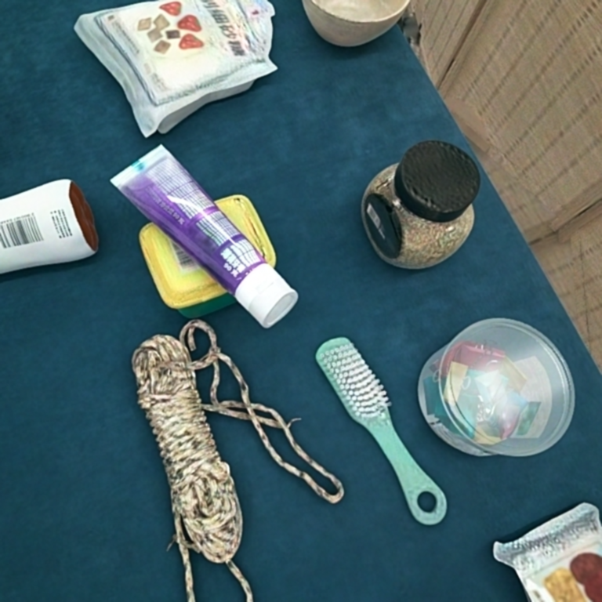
the spot at [589, 346] z-depth (mm) = 1153
closer: the purple toothpaste tube at [217, 233] or the white snack bag at [168, 64] = purple toothpaste tube
the white bottle at [41, 221] distance to camera (mm) = 363
the spot at [368, 16] distance to camera (mm) = 532
